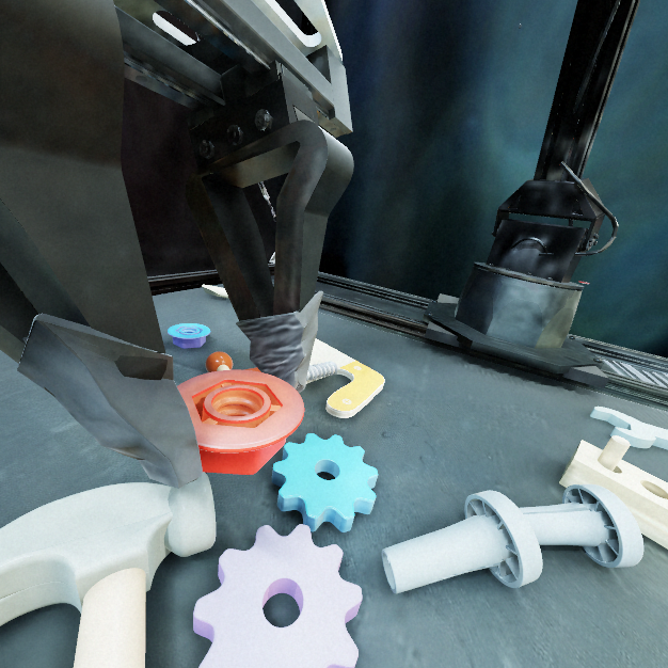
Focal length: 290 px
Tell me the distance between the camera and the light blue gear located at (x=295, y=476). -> About 14.2 cm from the camera.
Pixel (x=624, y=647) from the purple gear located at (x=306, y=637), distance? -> About 12.0 cm apart.
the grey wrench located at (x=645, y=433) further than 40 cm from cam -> nope
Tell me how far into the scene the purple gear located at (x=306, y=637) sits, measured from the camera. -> Roughly 8.8 cm.
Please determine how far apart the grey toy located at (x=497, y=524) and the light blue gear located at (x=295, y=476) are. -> About 8.9 cm apart.
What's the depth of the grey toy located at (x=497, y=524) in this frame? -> Looks like 11.8 cm.
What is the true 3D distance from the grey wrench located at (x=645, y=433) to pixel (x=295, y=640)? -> 30.5 cm or so.
